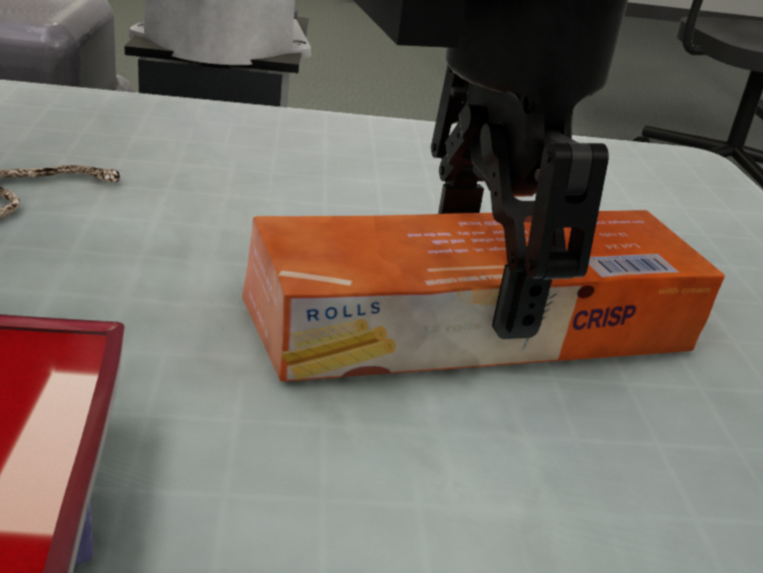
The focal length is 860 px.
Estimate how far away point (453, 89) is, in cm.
45.6
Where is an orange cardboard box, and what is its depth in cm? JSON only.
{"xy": [357, 271], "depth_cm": 40.9}
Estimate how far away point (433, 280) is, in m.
0.409
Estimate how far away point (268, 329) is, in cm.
41.8
